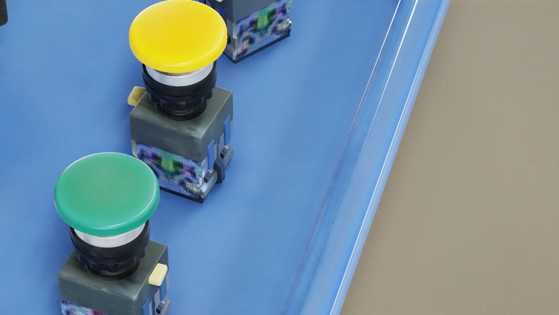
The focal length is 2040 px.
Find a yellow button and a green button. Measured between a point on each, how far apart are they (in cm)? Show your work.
Yellow button: at (195, 141), depth ≈ 79.8 cm
Green button: at (110, 259), depth ≈ 73.2 cm
Difference in the image plane ≈ 5.5 cm
Depth difference = 79.8 - 73.2 = 6.6 cm
Total distance = √(difference in the image plane² + depth difference²) = √(5.5² + 6.6²) = 8.6 cm
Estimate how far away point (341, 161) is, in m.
0.837
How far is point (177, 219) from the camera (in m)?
0.820
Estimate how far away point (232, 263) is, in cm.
80.4
